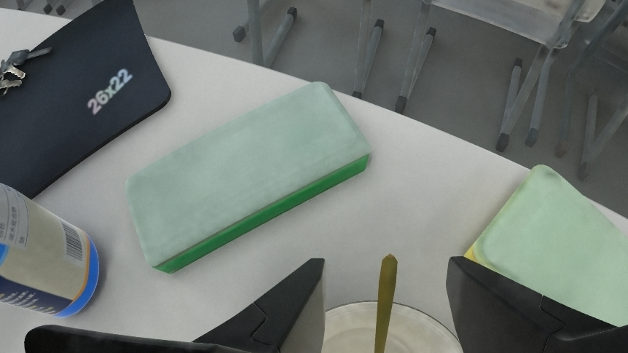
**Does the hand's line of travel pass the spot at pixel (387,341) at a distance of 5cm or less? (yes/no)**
No.

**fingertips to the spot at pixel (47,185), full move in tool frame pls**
Left: 27.4cm; down: 1.5cm; forward: 16.5cm.

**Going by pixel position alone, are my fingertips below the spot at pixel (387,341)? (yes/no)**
No.

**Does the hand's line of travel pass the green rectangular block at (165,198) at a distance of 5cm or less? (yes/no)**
No.

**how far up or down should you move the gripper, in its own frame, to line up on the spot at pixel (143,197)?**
Down: 1.3cm.

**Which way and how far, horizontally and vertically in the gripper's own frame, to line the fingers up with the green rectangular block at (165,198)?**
Left: 12.4cm; down: 1.4cm.

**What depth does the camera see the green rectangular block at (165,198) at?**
22.2cm.

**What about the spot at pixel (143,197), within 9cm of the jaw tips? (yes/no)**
No.

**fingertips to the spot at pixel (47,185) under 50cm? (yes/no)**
Yes.

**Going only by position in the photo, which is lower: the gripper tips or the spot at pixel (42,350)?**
The spot at pixel (42,350).

